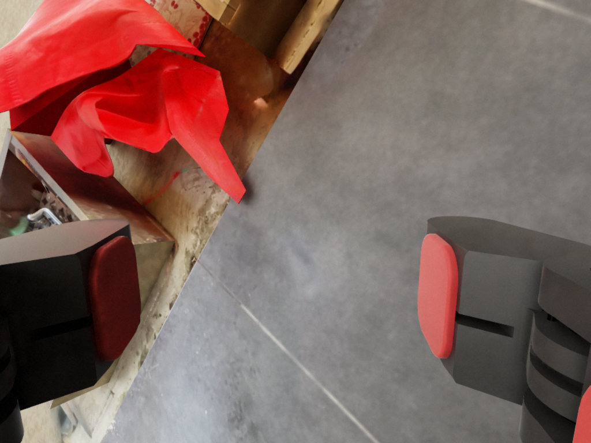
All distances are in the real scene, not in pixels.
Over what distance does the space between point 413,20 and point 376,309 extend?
11.72 inches

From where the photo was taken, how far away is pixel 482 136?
32.1 cm

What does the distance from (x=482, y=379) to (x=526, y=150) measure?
0.929ft

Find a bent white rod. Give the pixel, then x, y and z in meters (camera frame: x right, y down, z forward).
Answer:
(49, 213), at (-0.434, -0.014, 0.614)

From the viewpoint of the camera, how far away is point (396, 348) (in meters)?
0.36

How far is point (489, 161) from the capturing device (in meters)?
0.32

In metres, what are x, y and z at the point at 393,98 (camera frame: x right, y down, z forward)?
(0.101, -0.126, 0.359)

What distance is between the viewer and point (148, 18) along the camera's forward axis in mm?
398

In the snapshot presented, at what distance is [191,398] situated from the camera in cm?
50.5

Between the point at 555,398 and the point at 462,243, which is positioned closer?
the point at 555,398

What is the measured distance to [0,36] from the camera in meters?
0.79

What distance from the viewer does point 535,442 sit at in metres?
0.07

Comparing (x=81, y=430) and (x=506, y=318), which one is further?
(x=81, y=430)

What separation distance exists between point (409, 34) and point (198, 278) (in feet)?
1.30

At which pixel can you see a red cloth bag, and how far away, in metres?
[44, 86], 0.407 metres

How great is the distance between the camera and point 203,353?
0.49 m

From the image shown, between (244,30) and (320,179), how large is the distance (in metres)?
0.19

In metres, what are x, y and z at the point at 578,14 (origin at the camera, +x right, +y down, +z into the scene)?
(0.232, -0.171, 0.286)

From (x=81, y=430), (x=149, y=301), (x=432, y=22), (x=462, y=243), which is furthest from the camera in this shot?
(x=81, y=430)
